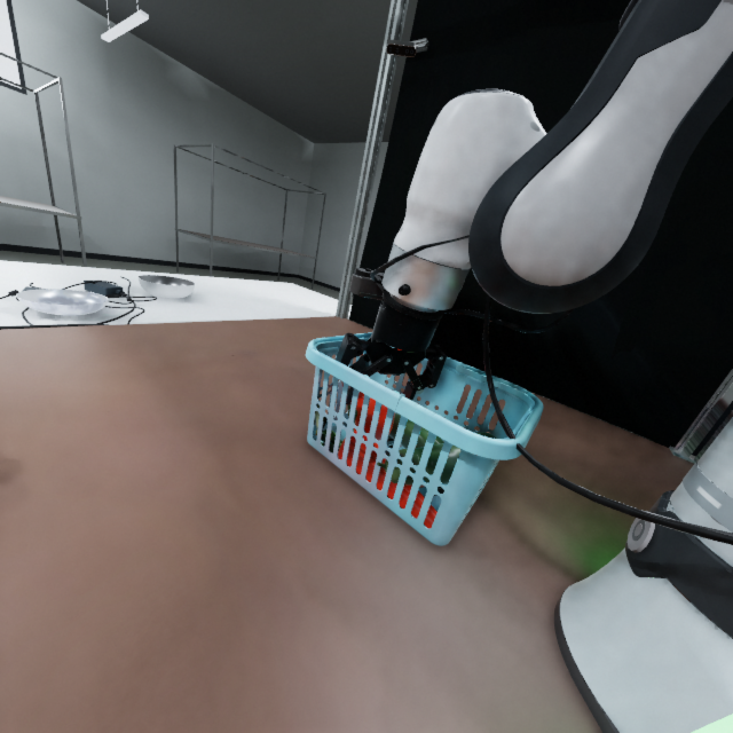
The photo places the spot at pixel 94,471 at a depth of 31 cm.
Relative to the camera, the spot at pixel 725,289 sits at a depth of 62 cm.
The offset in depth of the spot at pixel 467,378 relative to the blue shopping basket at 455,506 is 14 cm.
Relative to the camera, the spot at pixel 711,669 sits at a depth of 17 cm.
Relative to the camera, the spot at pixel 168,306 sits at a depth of 89 cm.
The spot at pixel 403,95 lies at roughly 97 cm from the camera.
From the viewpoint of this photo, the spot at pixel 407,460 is 30 cm away.
